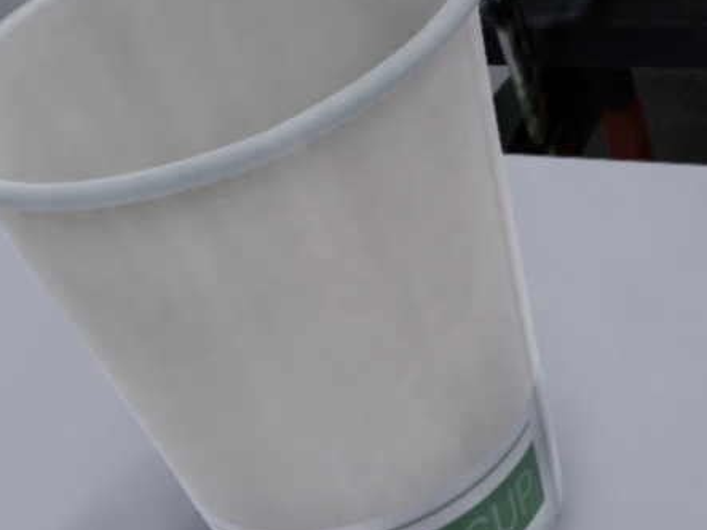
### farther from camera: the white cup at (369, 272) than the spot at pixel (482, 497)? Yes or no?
no

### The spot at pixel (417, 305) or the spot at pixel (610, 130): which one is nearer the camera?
the spot at pixel (417, 305)

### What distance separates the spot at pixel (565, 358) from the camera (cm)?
31.9 centimetres

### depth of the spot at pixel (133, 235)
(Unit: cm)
21.7 centimetres

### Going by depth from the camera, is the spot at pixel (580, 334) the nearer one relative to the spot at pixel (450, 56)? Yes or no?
no

